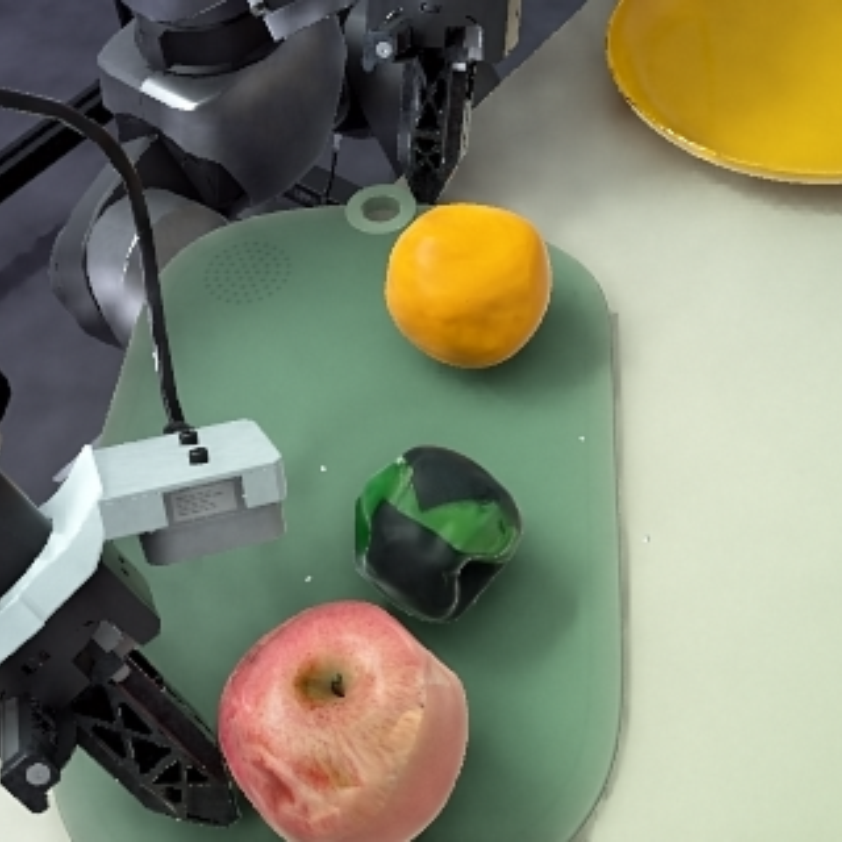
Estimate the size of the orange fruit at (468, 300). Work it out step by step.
Physical span ≈ 6.4 cm
Edges: (468, 205), (468, 367)
Span in pixels = 367 - 205 = 162 px
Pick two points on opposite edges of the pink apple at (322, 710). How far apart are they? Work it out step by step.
Physical span ≈ 7.4 cm
Edges: (255, 643), (432, 820)
Span in pixels = sqrt((432 - 255)^2 + (820 - 643)^2) = 250 px
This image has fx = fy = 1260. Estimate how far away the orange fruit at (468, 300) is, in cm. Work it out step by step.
Depth = focal length * physical span / span in pixels = 1260 * 6.4 / 162 = 49.8 cm
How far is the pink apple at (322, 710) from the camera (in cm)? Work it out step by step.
Depth = focal length * physical span / span in pixels = 1260 * 7.4 / 250 = 37.3 cm
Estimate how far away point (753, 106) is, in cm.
61.5
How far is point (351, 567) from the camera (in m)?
0.47
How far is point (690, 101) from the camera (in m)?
0.62
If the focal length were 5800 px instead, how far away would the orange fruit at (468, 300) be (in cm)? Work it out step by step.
Depth = focal length * physical span / span in pixels = 5800 * 6.4 / 162 = 229.1 cm
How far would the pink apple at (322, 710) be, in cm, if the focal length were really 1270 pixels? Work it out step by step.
Depth = focal length * physical span / span in pixels = 1270 * 7.4 / 250 = 37.6 cm
